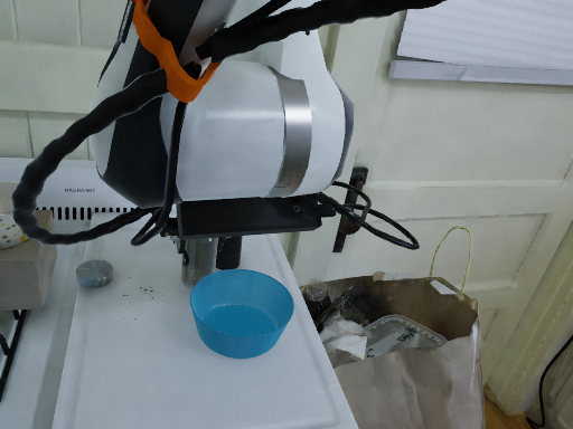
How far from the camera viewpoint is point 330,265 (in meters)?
1.24

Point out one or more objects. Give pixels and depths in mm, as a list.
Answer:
- blue bowl (269,313): 595 mm
- metal jar lid (85,273): 598 mm
- stove grate (21,320): 587 mm
- white wrapper (356,346): 822 mm

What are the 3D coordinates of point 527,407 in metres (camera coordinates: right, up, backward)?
(0.896, -0.717, -1.753)

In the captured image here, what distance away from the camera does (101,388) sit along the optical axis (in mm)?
471

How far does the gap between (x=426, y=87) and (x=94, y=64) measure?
2.278 ft

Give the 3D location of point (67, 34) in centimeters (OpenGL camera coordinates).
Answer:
(-31.8, 26.3, -68.6)

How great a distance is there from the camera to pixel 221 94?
0.941 feet

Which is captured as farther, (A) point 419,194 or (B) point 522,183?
(B) point 522,183

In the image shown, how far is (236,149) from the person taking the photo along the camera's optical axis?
292 mm

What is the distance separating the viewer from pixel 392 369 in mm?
708

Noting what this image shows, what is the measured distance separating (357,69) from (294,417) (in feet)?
1.93

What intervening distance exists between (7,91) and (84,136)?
0.57 m

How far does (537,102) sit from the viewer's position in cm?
116.4

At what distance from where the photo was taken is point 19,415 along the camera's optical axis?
47.8 centimetres

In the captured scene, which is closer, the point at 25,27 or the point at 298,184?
the point at 298,184

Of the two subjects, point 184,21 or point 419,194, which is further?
point 419,194

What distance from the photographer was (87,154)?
2.592 feet

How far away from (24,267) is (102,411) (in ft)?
0.65
